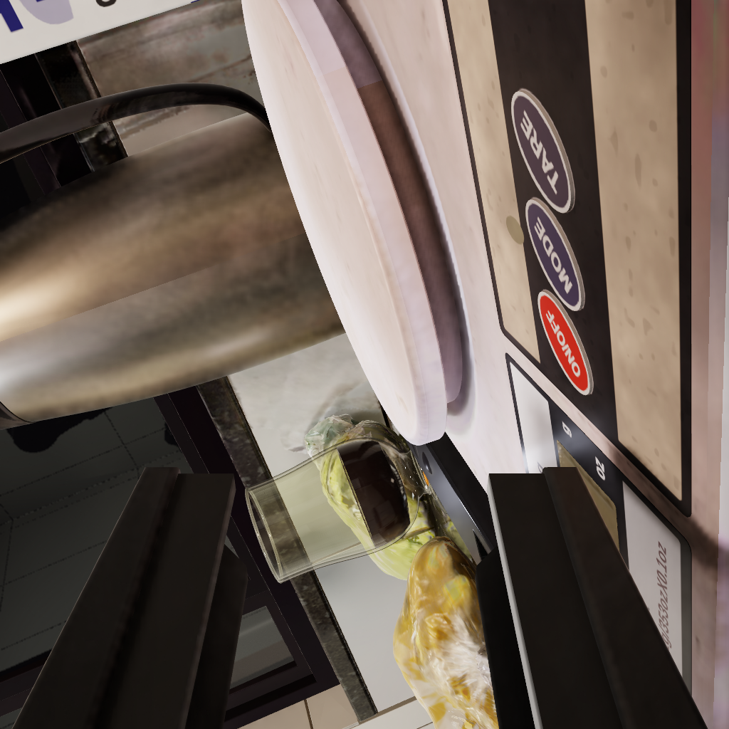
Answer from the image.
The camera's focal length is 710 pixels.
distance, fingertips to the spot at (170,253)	27.6 centimetres
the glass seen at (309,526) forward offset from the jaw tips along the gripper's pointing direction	22.0 centimetres
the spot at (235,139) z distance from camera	36.6 centimetres
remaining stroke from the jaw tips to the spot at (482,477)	8.6 centimetres
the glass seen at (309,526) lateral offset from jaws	Left 3.2 centimetres
